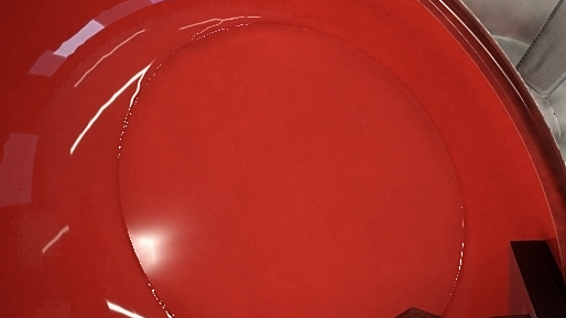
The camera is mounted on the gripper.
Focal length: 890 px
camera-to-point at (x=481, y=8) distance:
234 mm.
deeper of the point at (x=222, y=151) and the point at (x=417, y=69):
The point at (x=222, y=151).
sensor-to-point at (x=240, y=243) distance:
225 mm.
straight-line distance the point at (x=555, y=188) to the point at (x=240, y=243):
104 mm.
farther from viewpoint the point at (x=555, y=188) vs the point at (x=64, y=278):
The point at (x=64, y=278).
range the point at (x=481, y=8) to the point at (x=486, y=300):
83 mm.
